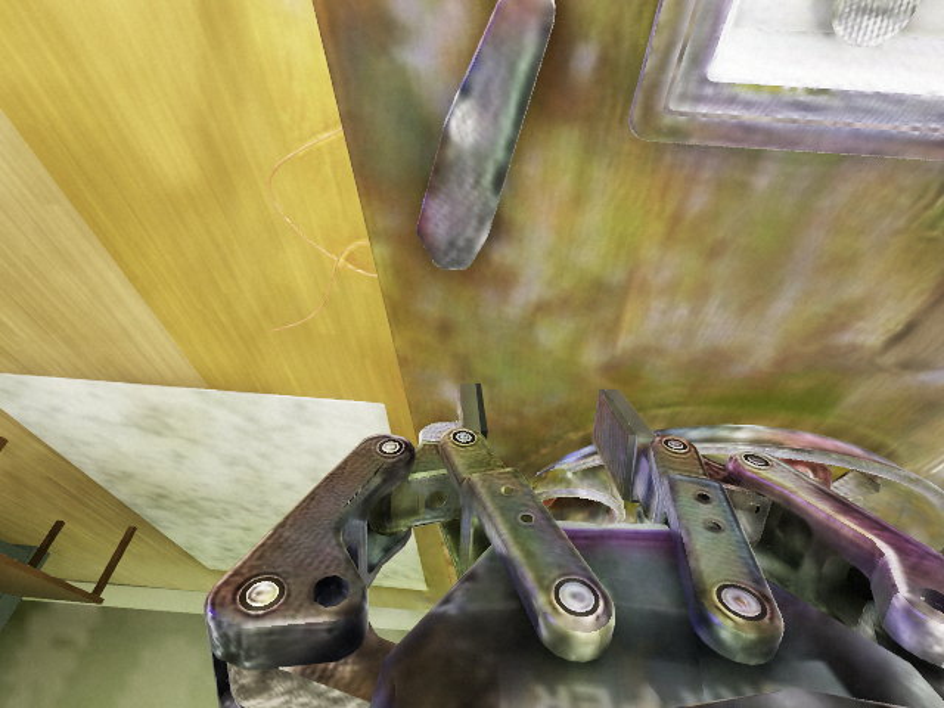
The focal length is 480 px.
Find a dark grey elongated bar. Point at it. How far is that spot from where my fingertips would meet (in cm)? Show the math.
Where the fingertips would meet: pixel (536, 410), depth ~ 17.4 cm
Dark grey elongated bar: pixel (481, 98), depth ~ 15.6 cm
Ahead = object depth - fingertip depth = 15.6 - 17.4 = -1.8 cm
Right of the fingertips ~ -2.0 cm
Down from the fingertips ~ -10.3 cm
Total distance = sqrt(ahead**2 + right**2 + down**2) = sqrt((-1.8)**2 + (-2.0)**2 + (-10.3)**2) = 10.6 cm
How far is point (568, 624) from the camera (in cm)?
6.8
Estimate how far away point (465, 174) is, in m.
0.177
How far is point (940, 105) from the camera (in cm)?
13.4
